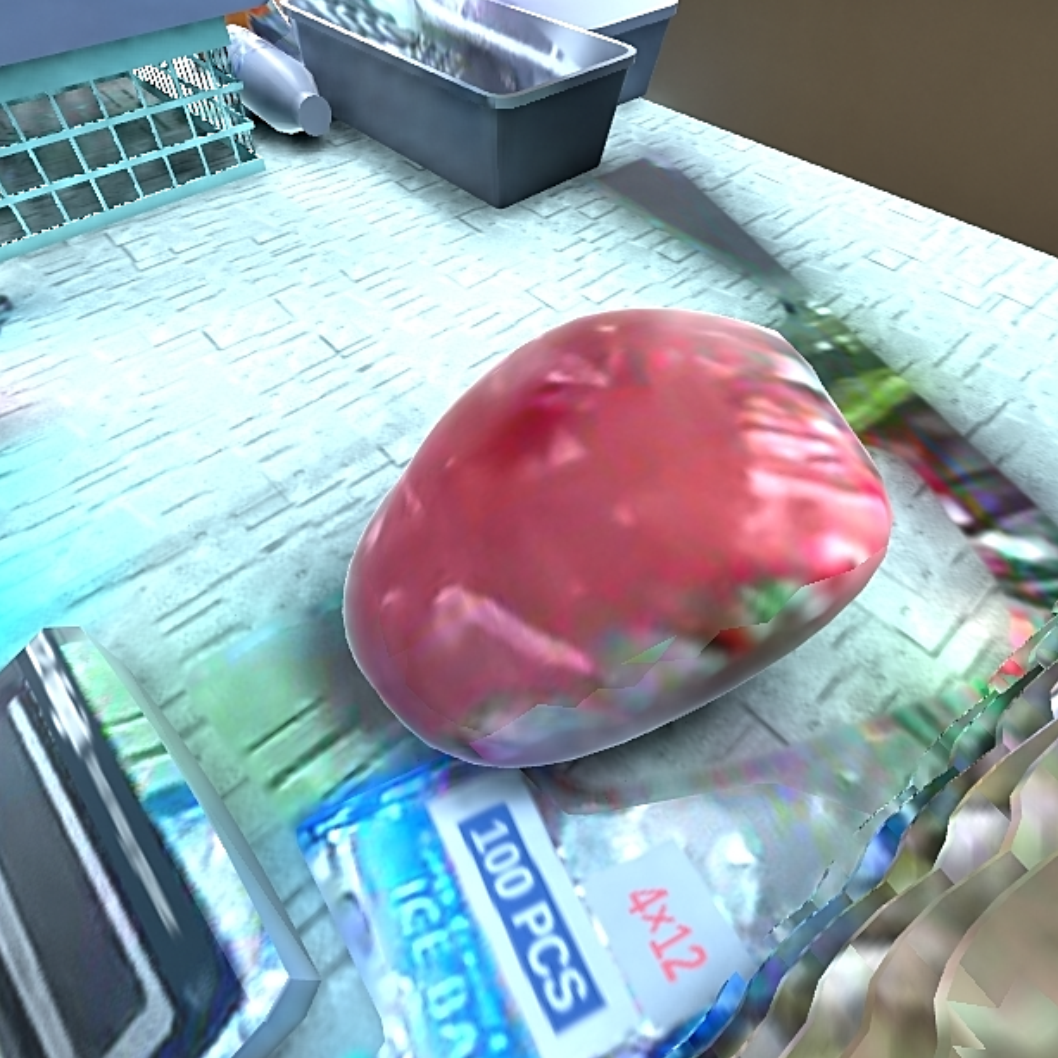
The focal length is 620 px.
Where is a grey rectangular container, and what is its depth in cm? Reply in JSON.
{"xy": [370, 45], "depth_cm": 43.2}
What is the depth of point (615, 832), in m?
0.20
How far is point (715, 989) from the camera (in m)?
0.17
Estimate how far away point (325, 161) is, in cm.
48.9
